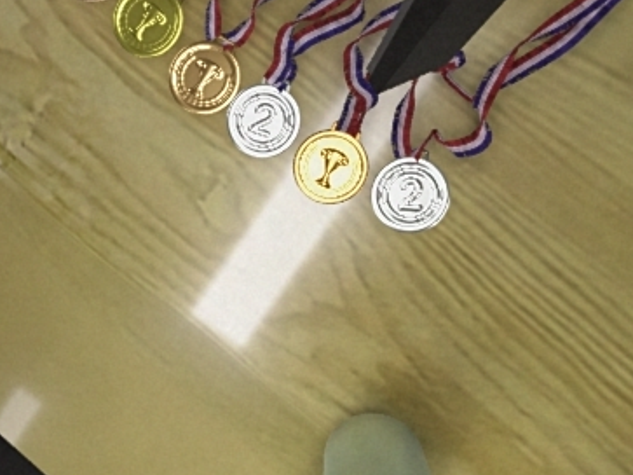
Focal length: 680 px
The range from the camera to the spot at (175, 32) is 0.343 metres.
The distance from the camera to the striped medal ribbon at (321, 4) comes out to 0.343 metres.
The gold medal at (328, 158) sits 0.350 metres from the camera.
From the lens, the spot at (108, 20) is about 0.346 metres away.
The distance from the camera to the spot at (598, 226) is 0.357 metres.
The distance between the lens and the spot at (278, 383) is 0.362 metres.
